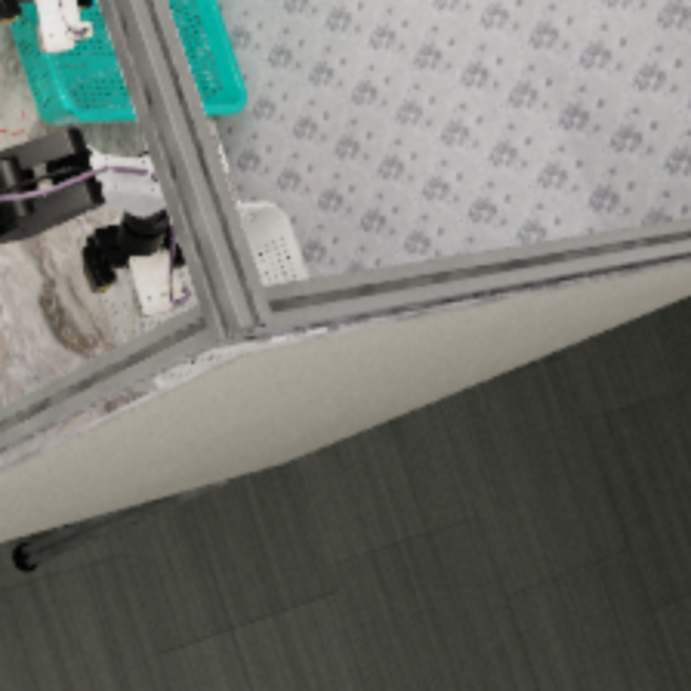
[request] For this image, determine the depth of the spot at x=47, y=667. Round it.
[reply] Roughly 3.3 m
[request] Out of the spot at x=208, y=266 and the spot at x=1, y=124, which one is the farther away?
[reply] The spot at x=1, y=124
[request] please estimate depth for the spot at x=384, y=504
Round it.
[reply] Roughly 4.0 m
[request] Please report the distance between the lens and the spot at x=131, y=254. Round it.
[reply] Roughly 2.4 m
